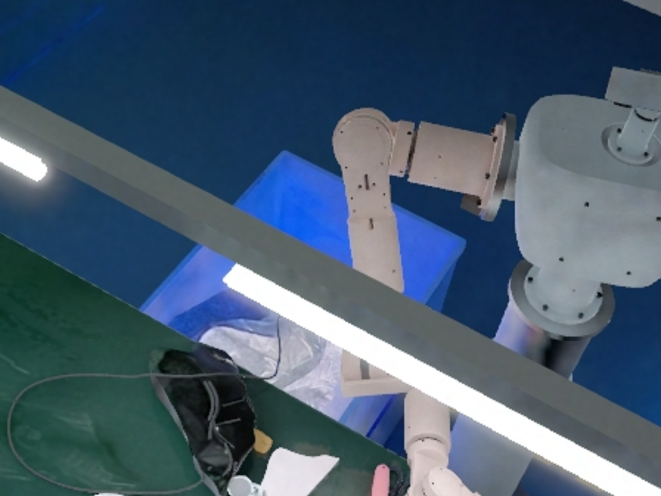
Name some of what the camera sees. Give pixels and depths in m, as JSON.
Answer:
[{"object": "black bag", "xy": [222, 411], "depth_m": 1.803}, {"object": "white cloth", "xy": [298, 476], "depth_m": 1.804}]

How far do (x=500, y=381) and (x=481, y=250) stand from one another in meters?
2.17

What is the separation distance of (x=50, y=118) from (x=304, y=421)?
880mm

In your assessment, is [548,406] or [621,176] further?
[621,176]

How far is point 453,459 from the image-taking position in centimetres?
214.4

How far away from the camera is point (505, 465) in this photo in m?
2.05

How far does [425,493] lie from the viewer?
1309 mm

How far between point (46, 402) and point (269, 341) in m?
0.51

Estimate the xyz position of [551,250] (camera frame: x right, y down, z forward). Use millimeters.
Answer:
(336, 3, 1524)

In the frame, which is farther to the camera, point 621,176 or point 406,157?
point 406,157

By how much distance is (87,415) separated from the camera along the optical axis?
72.74 inches

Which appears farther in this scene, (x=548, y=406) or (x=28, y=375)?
(x=28, y=375)

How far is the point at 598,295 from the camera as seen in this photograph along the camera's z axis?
1.72m

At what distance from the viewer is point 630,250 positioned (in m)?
1.49

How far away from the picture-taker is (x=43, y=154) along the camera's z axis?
1199mm

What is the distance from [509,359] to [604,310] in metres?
0.73

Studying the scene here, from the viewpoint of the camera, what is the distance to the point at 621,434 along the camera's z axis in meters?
1.00

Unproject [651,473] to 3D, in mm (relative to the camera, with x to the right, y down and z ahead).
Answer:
(322, 226, 1000)
